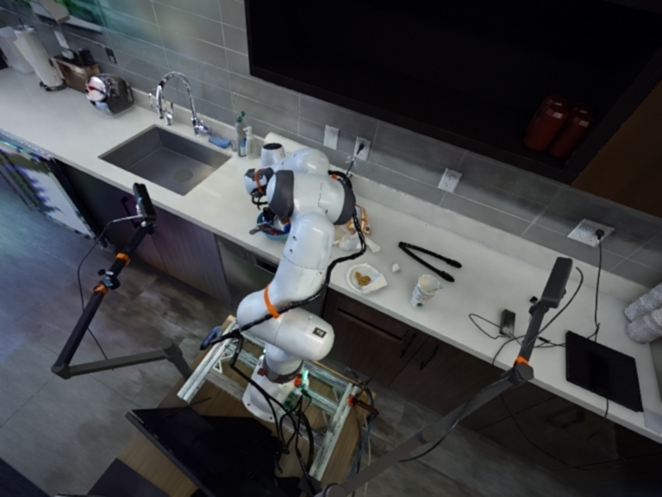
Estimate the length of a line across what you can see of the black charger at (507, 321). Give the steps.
Real span ≈ 11.3 cm
Opposite edges: (506, 336), (509, 310)
Apparent span = sqrt((509 - 506)^2 + (336 - 310)^2) = 26 px
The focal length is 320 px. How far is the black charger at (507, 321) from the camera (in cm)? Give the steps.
Distance from the camera = focal length * real span / apparent span = 320 * 11.3 / 26 = 139.1 cm
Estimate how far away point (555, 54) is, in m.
1.03
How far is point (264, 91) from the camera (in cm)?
160.6
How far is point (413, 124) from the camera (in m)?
1.05
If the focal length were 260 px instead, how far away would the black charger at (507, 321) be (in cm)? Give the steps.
Distance from the camera = focal length * real span / apparent span = 260 * 11.3 / 26 = 113.0 cm
